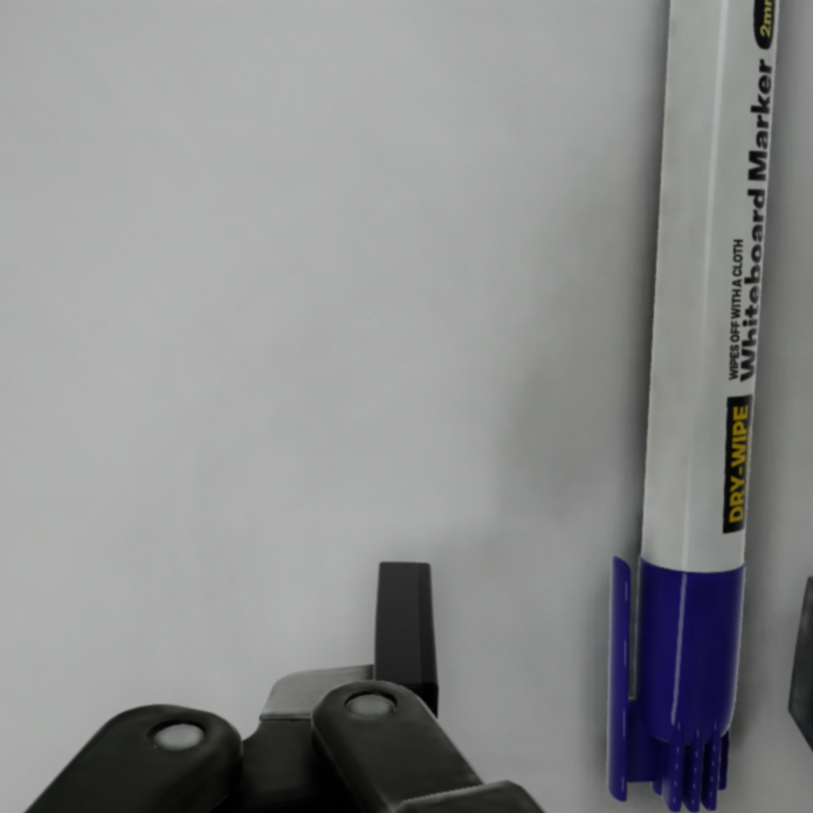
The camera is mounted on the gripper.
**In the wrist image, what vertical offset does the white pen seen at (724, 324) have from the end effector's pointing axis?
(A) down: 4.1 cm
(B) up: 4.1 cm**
B

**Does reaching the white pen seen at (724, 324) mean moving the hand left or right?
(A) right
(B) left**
A

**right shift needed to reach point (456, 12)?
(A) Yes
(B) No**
B

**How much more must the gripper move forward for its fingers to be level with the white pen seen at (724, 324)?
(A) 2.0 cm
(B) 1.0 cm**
B

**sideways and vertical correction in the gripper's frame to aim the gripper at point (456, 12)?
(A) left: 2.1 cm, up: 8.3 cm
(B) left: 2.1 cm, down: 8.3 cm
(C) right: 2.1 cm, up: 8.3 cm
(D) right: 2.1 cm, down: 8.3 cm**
A

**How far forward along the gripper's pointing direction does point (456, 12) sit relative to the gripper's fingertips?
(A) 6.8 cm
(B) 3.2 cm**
B

